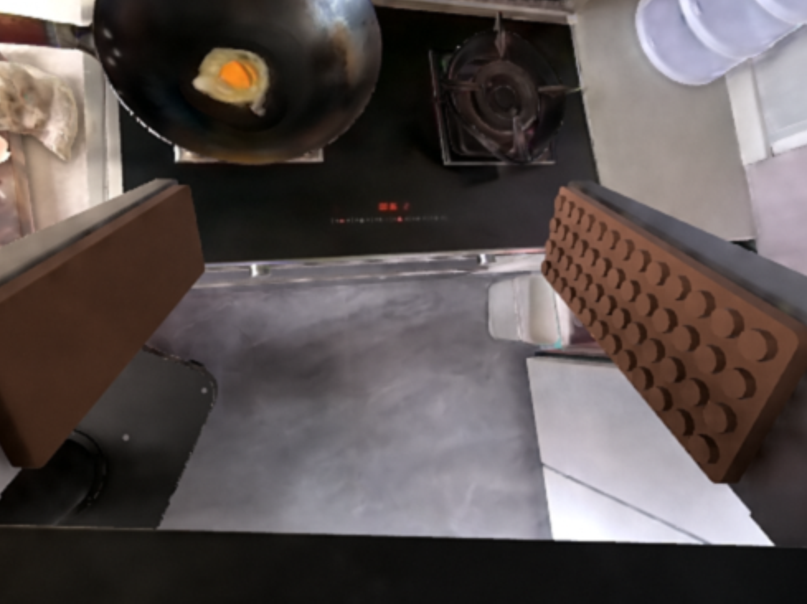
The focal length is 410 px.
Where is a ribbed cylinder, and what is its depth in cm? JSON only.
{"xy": [684, 50], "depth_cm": 84.9}
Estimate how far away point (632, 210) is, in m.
0.067
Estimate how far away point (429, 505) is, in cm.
145.7
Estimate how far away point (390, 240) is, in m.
0.717
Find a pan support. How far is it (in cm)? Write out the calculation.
Position in the image: (537, 61)
Edges: (458, 48), (555, 136)
Span in the image = √((555 - 458)² + (136 - 48)²) = 131 px
Real span ≈ 24.0 cm
Distance = focal length · real span / span in the image = 410 · 24.0 / 131 = 75.1 cm
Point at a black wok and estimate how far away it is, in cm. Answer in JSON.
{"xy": [139, 45], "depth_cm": 54.5}
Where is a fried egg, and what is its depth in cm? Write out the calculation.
Position in the image: (228, 78)
Edges: (201, 64), (268, 88)
Span in the image = √((268 - 201)² + (88 - 64)²) = 71 px
Real span ≈ 9.9 cm
Distance = focal length · real span / span in the image = 410 · 9.9 / 71 = 57.2 cm
